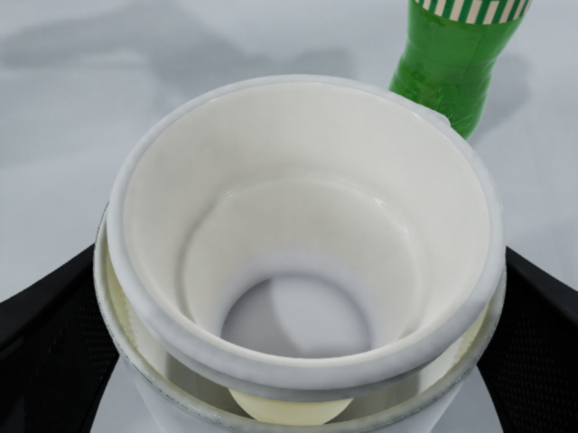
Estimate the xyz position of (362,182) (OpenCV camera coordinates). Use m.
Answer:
(0.020, -0.009, 0.118)

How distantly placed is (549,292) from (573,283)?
18.1 cm

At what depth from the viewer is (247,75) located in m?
0.345

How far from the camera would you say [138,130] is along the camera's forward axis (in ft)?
1.004

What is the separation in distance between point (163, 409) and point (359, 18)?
0.393 metres

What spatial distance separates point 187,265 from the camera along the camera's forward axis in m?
0.106

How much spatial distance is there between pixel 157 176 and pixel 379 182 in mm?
56

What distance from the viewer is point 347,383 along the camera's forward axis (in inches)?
2.40

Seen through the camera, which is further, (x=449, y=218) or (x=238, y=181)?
(x=238, y=181)

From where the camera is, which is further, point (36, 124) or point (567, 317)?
point (36, 124)

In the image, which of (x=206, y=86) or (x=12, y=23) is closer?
(x=206, y=86)

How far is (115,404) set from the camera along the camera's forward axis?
0.648 ft

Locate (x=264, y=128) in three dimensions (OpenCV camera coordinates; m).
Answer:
(-0.006, -0.022, 0.110)

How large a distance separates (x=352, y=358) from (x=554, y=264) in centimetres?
22.5

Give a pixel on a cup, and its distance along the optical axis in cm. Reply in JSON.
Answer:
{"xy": [240, 259], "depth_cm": 13.7}

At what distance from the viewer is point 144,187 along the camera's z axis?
87 millimetres

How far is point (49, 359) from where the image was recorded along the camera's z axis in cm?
8.1

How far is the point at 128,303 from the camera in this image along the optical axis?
0.102m
